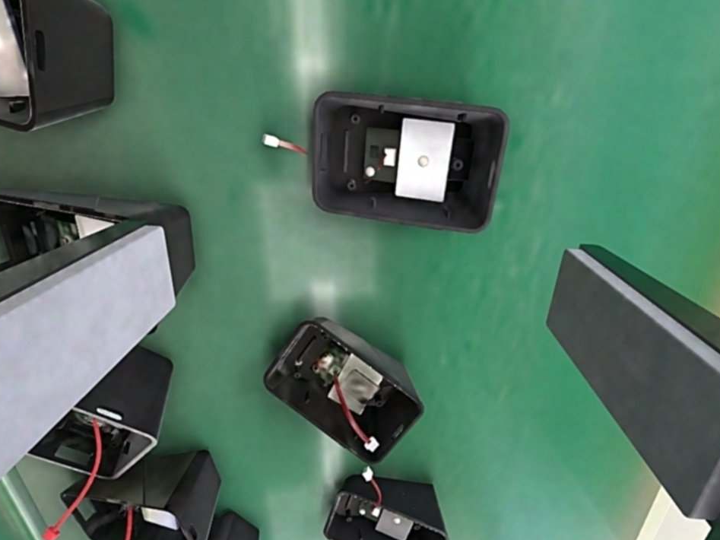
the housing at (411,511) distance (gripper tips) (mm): 191
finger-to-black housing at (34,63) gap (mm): 100
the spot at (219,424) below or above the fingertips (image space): below
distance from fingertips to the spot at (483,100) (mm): 119
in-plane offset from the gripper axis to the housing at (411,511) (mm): right by 21 and down by 172
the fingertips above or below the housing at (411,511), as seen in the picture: above
